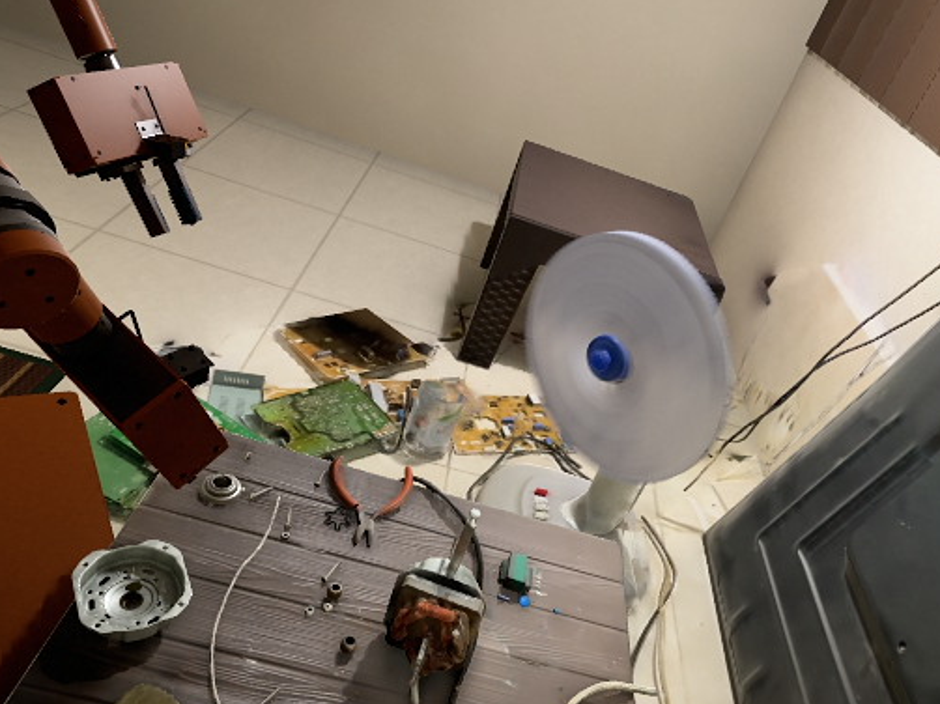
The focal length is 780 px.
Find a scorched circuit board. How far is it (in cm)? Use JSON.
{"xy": [335, 342], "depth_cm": 178.2}
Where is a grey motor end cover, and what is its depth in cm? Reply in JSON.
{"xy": [146, 609], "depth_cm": 70.7}
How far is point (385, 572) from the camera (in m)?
0.838
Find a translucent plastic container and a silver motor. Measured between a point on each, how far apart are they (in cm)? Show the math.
Translucent plastic container: pixel (430, 406), depth: about 157.2 cm
Silver motor: pixel (434, 602), depth: about 72.7 cm
Offset across the image: about 14.9 cm
Depth offset = 157.2 - 72.7 = 84.5 cm
Distance = sqrt(offset across the image^2 + depth offset^2) = sqrt(14.9^2 + 84.5^2) = 85.8 cm
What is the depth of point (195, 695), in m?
0.666
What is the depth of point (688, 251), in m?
1.935
